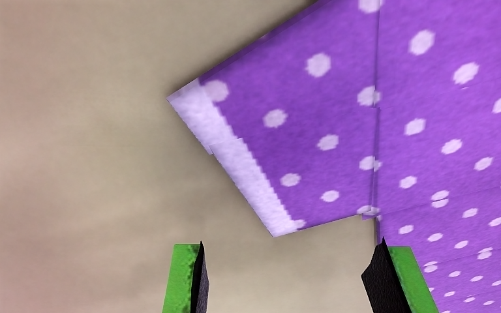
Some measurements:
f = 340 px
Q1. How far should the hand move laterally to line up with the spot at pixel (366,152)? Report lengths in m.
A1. right 0.038 m

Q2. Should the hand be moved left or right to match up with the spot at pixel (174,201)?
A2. left

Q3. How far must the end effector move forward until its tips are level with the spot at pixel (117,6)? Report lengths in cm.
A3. roughly 4.1 cm

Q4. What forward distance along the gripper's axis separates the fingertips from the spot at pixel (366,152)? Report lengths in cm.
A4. roughly 5.1 cm

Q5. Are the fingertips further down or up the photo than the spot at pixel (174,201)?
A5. down

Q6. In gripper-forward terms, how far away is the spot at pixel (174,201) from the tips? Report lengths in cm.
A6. roughly 4.8 cm

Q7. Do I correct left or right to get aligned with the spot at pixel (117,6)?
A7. left

